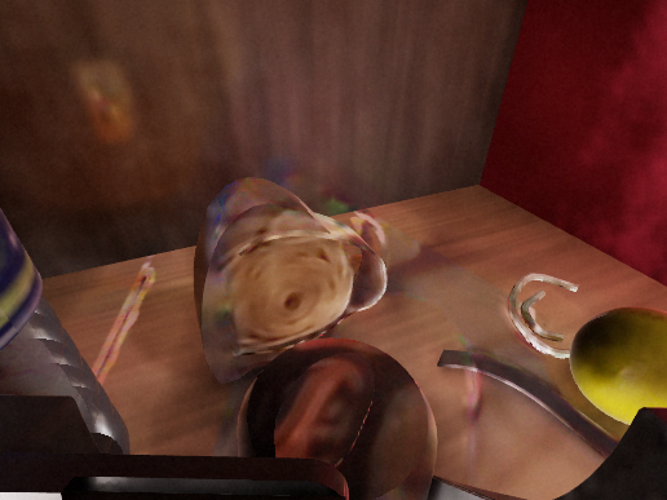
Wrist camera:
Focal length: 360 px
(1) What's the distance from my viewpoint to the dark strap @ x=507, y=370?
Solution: 220 mm
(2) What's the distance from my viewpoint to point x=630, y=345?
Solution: 171 mm
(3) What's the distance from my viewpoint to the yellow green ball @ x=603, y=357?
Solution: 178 mm
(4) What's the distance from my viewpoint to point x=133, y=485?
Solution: 37 mm
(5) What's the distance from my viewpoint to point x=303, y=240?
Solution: 185 mm
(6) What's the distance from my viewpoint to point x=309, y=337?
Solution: 219 mm
